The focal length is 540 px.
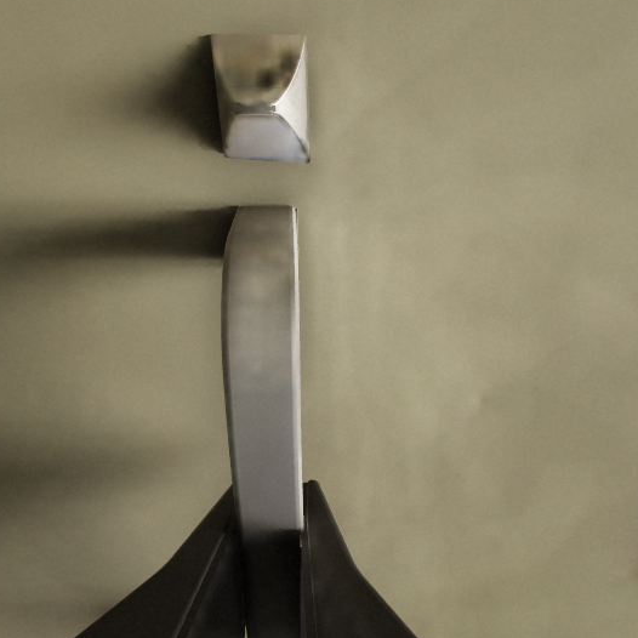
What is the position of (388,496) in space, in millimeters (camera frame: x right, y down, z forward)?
(15, 38, 111)

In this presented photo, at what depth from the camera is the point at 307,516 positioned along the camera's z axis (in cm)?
7.8

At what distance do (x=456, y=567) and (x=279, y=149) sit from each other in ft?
0.320

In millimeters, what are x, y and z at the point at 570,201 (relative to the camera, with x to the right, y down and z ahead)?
(41, -19, 89)

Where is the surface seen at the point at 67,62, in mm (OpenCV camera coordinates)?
(-36, -36, 79)

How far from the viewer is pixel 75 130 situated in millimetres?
82

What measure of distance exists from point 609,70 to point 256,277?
0.062m

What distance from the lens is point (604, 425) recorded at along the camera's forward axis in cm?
10.6

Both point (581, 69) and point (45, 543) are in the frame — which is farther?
point (45, 543)

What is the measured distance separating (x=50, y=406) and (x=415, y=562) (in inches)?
3.31

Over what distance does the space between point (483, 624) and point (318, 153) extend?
0.381ft

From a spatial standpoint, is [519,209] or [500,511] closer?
[519,209]

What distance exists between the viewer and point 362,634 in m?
0.052

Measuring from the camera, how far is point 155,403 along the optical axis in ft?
0.329

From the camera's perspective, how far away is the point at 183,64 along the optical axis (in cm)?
7.9

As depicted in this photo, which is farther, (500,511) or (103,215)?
(500,511)

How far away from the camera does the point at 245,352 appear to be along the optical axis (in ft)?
0.211

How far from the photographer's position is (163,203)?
8.7cm

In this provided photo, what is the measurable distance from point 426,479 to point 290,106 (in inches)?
2.98

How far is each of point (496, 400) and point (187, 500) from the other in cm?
6.6

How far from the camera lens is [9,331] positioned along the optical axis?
9.4 centimetres
